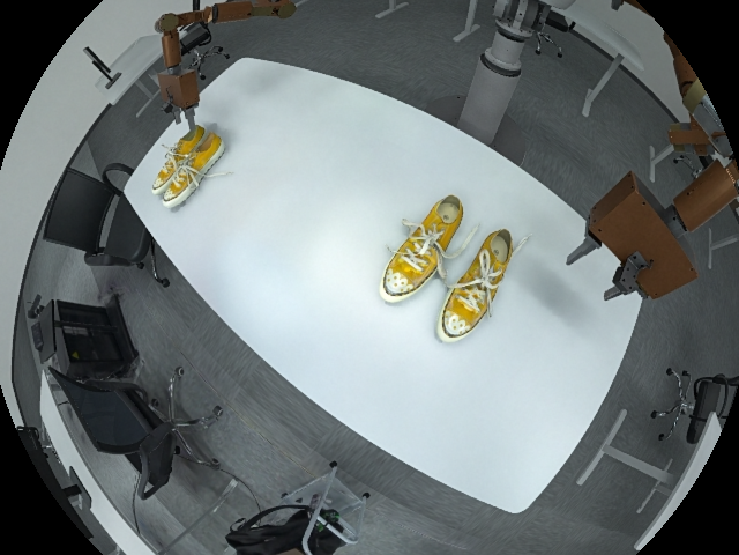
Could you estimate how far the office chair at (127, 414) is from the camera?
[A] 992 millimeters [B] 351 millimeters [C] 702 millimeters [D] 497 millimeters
C
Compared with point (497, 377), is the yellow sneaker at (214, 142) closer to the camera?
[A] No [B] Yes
A
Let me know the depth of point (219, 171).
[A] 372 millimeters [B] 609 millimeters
B
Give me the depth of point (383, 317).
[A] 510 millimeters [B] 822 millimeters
A
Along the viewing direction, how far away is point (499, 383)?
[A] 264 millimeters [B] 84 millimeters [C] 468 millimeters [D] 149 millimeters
C
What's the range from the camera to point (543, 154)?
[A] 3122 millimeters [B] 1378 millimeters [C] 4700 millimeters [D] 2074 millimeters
B
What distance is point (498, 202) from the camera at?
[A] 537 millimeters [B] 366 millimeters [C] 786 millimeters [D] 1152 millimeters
A
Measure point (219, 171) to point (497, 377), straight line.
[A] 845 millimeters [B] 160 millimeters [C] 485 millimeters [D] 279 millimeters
A
